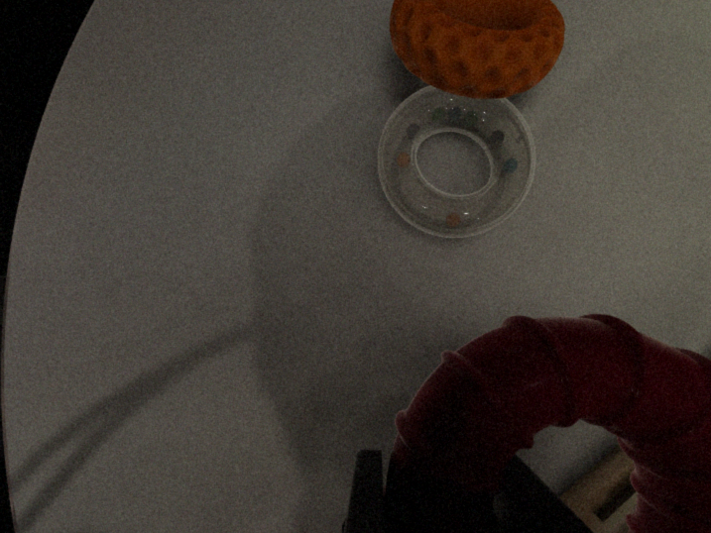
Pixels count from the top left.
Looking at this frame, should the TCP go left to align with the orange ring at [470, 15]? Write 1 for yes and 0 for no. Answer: 0
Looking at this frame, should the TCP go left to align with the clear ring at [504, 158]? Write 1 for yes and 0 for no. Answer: 0
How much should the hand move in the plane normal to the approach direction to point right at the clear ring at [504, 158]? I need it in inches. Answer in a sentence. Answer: The alignment correction needed for the clear ring at [504, 158] in the end effector's frame is 1.9 inches right and 5.1 inches up.
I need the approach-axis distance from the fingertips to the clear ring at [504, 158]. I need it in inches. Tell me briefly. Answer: Still 1.9 inches.
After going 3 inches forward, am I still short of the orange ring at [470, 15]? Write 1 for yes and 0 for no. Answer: 0
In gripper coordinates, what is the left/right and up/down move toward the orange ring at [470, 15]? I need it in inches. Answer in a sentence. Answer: The gripper should go 1.4 inches right and 8.6 inches up.
